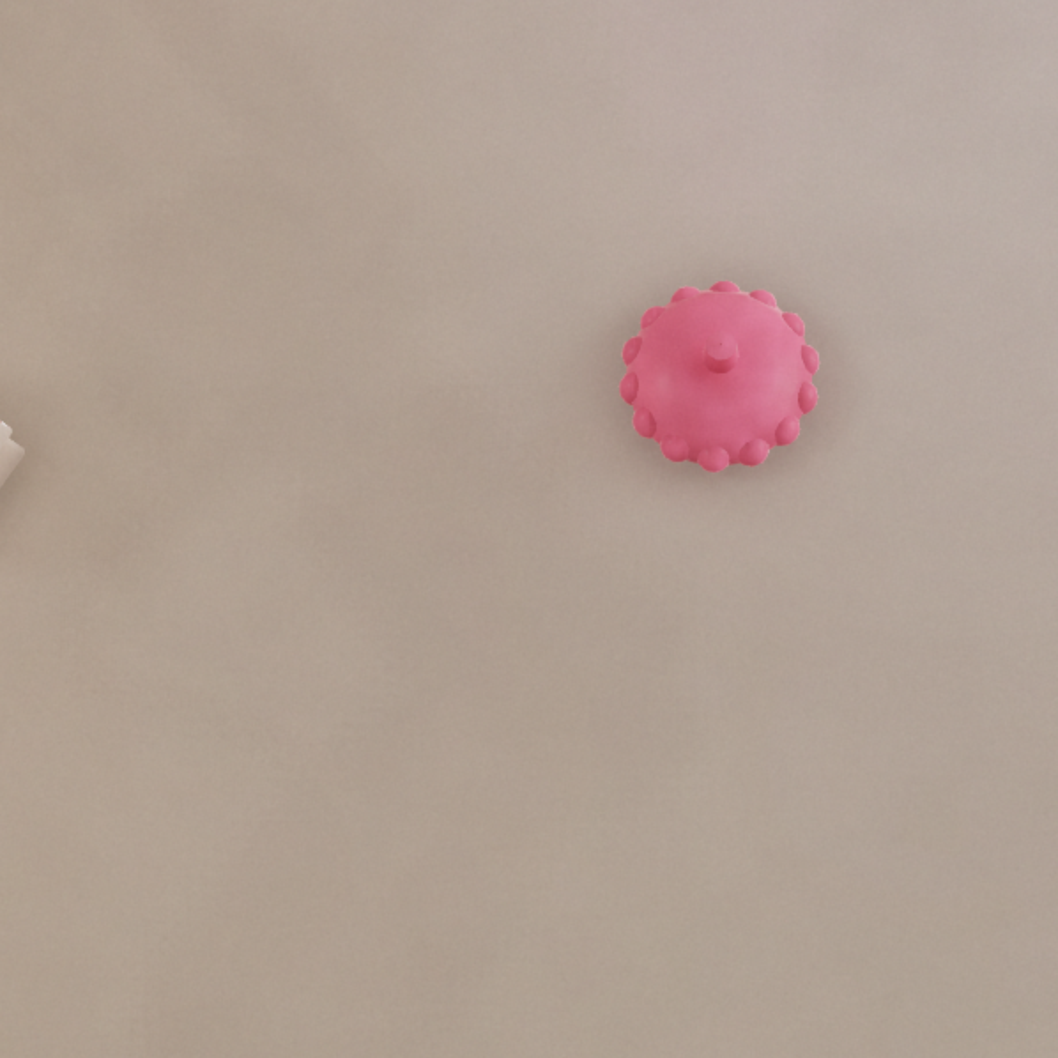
estimated width of the pink round toy: 25 millimetres.
the pink round toy z-depth: 177 millimetres.
